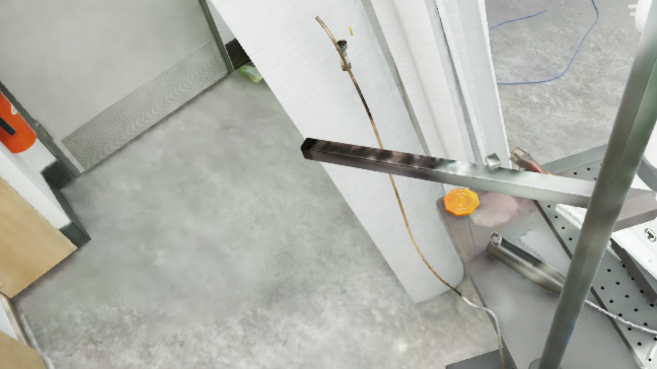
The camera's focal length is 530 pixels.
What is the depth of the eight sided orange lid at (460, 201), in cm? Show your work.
True span ≈ 6.3 cm
Endpoints: (445, 204), (478, 199)
Apparent span = sqrt((478 - 445)^2 + (204 - 199)^2) = 33 px
Distance from the camera = focal length * true span / apparent span = 530 * 6.3 / 33 = 101.2 cm
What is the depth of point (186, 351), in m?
1.932
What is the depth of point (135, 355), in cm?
196.8
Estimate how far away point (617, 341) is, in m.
0.823
